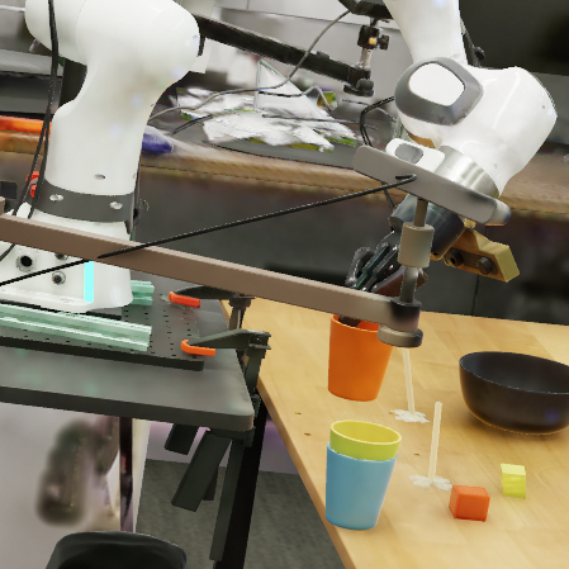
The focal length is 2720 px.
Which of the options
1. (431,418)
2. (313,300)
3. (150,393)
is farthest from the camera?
(431,418)

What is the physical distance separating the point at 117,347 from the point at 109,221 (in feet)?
0.507

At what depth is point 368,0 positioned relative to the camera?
11.883 feet

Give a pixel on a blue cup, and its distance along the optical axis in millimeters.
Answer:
[354, 498], 2897 millimeters

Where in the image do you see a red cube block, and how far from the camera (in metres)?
[463,496], 2.997 metres

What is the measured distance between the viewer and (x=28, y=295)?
3268 millimetres

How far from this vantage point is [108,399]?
3.087 metres

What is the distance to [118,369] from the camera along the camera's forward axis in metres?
3.207

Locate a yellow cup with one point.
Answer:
(369,434)

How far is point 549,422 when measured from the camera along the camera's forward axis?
3.335m

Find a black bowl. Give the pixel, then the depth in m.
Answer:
(521, 389), 3.308 m

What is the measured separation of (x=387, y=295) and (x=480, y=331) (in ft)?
2.799

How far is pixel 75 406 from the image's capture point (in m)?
3.085

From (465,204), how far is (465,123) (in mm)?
276

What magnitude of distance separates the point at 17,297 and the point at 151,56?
340 mm

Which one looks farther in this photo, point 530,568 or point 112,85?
point 112,85

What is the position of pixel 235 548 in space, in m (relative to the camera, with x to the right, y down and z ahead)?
(-0.070, 0.372, 3.842)

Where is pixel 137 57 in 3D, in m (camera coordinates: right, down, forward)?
(-0.171, -0.264, 3.170)

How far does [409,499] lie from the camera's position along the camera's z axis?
9.984 ft

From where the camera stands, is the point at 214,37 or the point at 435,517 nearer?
the point at 435,517

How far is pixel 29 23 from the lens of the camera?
3305 millimetres
